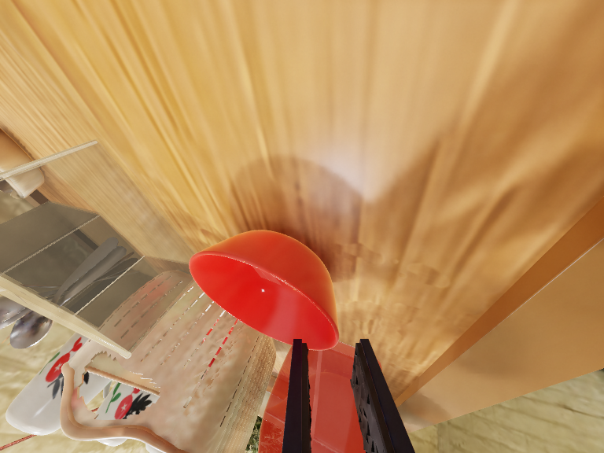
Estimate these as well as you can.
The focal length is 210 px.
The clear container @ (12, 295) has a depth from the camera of 101 mm.
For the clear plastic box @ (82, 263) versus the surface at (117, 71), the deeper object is the clear plastic box @ (82, 263).
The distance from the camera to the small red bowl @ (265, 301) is 147 mm.
